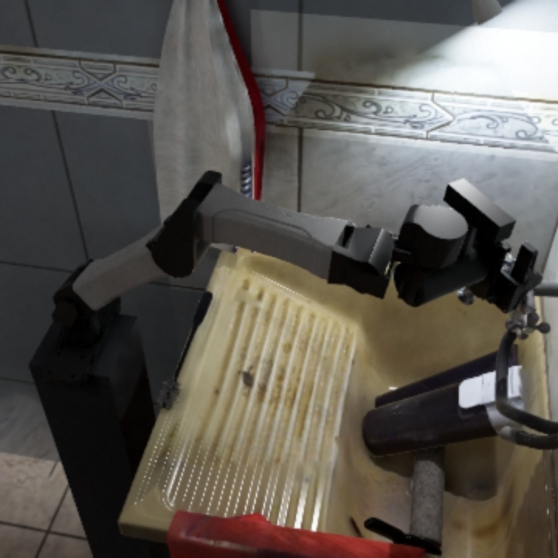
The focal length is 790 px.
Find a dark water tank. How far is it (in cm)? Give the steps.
Position in the image: (414, 427)
Edge pixels: (423, 393), (432, 447)
Size in pixels = sqrt((432 - 423)^2 + (447 - 393)^2) = 55 px
Real size: about 9.7 cm
Depth = focal length * real size / size in pixels = 790 * 9.7 / 55 = 139.3 cm
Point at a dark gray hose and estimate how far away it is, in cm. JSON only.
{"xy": [502, 378], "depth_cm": 112.8}
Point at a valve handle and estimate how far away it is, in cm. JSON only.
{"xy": [527, 327], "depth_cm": 102.9}
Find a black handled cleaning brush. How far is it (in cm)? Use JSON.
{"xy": [166, 402], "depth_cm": 120.7}
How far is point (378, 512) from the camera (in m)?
1.391
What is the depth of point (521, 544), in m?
1.169
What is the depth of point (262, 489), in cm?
120.5
